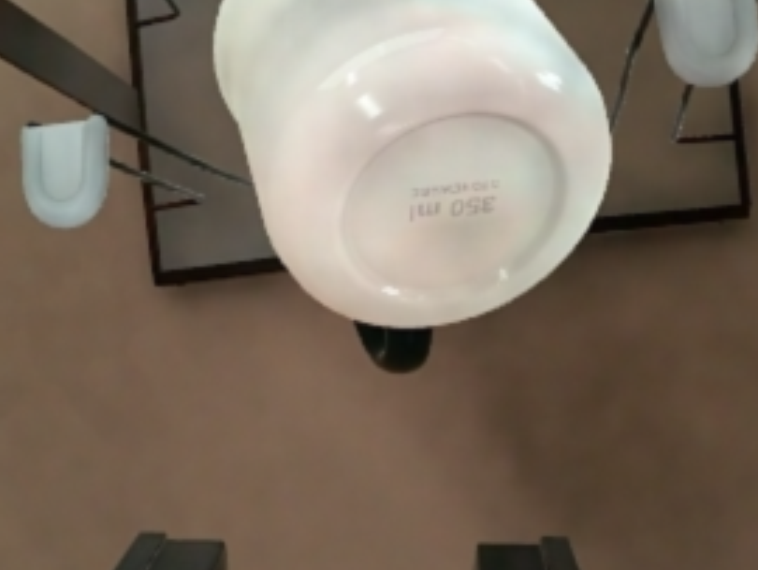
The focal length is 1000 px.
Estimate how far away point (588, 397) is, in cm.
37.2
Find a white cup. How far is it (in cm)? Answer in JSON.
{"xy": [383, 119], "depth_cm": 21.8}
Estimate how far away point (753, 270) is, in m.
0.367
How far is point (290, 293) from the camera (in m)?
0.391
